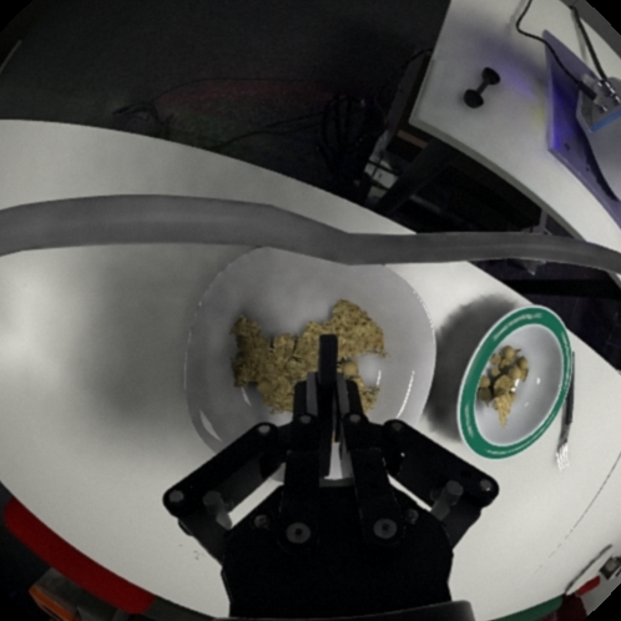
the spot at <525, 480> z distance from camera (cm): 29
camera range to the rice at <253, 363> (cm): 25
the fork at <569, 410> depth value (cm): 27
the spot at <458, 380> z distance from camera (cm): 27
